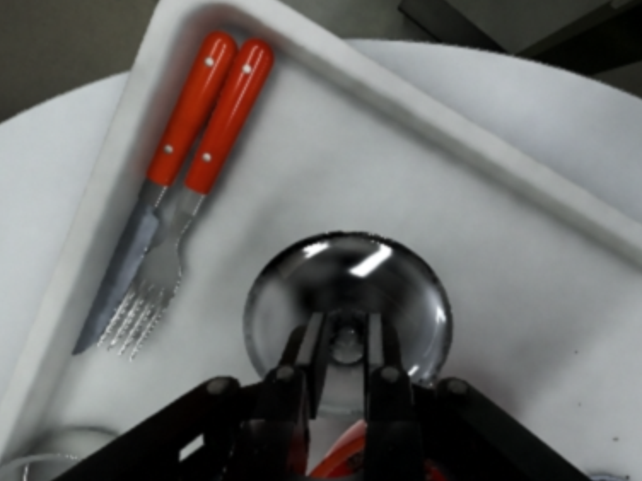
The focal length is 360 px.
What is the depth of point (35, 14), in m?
0.82
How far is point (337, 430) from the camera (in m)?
0.24
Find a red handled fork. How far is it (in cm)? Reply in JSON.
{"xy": [204, 168], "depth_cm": 18.9}
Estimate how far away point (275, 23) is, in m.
0.16
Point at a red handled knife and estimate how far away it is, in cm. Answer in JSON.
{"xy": [135, 241], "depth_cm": 20.3}
